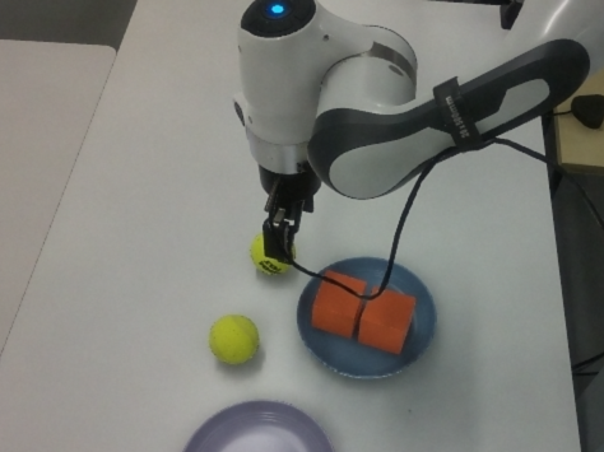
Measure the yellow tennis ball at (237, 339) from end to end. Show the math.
True size: about 6.7 cm
Edges: (208, 339), (259, 339)
Size in pixels = 259 - 208 = 51 px
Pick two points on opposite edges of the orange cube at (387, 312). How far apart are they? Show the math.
True size: about 8.4 cm
Edges: (377, 347), (394, 291)
Size in pixels = sqrt((394 - 377)^2 + (347 - 291)^2) = 59 px
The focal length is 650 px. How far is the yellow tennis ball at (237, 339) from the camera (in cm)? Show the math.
Depth = focal length * true size / size in pixels = 650 * 6.7 / 51 = 85.4 cm
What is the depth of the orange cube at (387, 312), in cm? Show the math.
Depth = focal length * true size / size in pixels = 650 * 8.4 / 59 = 92.5 cm
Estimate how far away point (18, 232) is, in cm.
101.4
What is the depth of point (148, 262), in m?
0.994
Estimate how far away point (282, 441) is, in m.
0.851
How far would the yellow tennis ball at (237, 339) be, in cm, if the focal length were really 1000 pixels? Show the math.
Depth = focal length * true size / size in pixels = 1000 * 6.7 / 51 = 131.4 cm
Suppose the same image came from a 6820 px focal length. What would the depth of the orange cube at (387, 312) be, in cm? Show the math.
Depth = focal length * true size / size in pixels = 6820 * 8.4 / 59 = 971.0 cm
